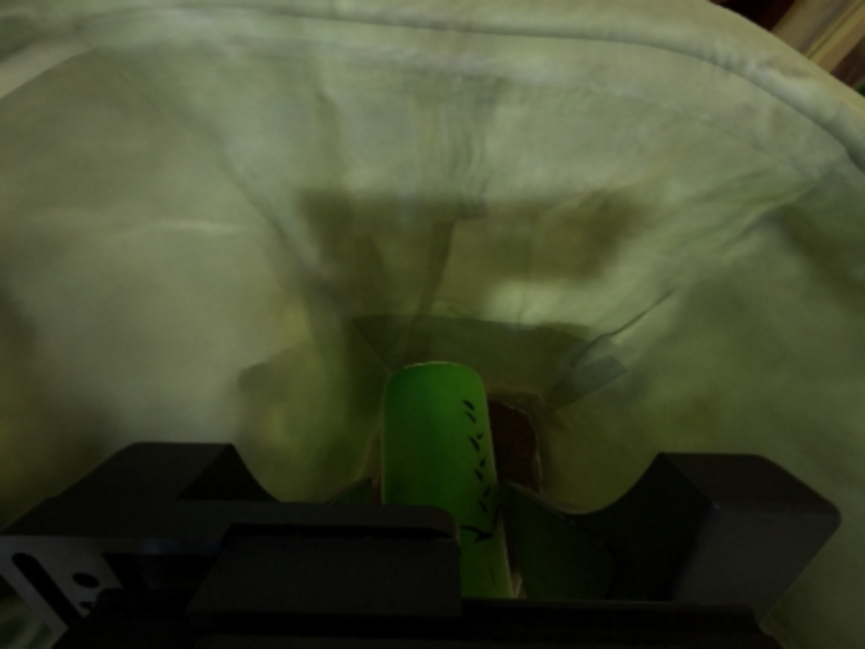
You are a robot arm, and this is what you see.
finger alignment to the spot at <465, 321>	Right: 0.014 m; up: 0.083 m
range to the spot at <492, 406> from gripper tips	0.082 m
lateral correction for the spot at <359, 367>	Left: 0.042 m
depth at the spot at <359, 367>	0.151 m
required vertical gripper shift to the spot at <359, 367>, wrist frame	Up: 0.056 m
end effector approach distance the spot at <465, 321>	0.024 m
